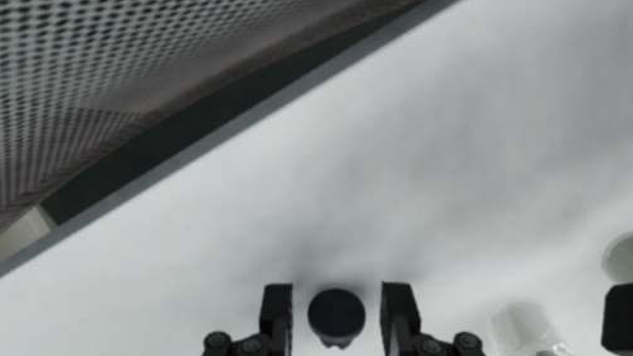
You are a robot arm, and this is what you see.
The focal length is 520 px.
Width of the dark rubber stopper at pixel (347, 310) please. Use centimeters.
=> 1.9 cm
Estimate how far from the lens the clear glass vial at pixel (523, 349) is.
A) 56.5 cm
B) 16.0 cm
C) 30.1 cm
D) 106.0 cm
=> B
